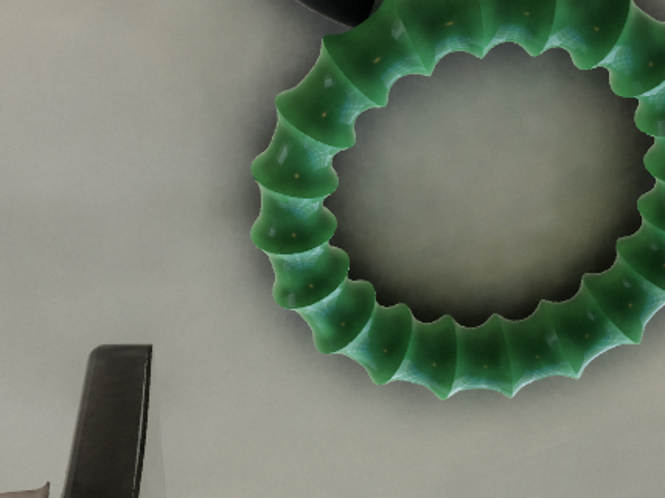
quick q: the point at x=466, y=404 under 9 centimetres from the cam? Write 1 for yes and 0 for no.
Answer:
0
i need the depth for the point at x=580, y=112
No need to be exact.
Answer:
around 21 centimetres
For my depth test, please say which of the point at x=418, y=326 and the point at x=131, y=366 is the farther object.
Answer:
the point at x=418, y=326
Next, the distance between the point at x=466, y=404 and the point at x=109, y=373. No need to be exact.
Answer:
around 9 centimetres
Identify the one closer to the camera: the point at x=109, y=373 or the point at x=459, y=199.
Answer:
the point at x=109, y=373
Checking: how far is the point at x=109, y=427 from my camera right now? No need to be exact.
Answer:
around 13 centimetres
